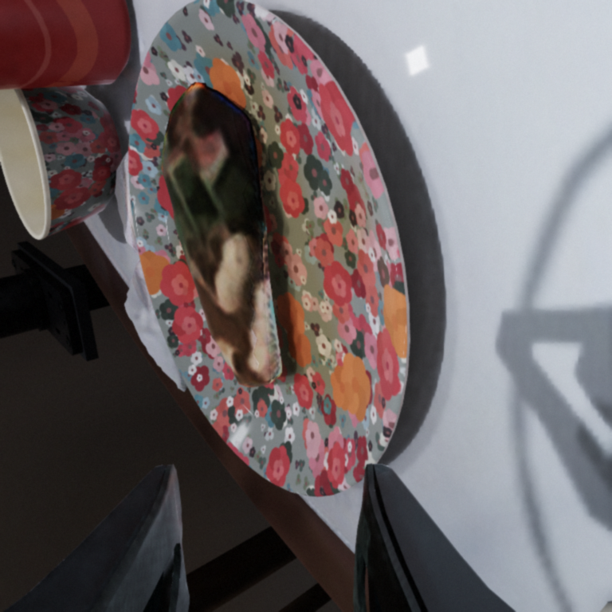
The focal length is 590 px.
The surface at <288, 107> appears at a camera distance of 9 inches.
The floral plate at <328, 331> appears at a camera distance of 10 inches.
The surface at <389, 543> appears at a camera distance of 3 inches.
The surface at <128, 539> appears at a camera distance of 3 inches.
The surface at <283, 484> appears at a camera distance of 11 inches.
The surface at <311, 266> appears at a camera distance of 9 inches.
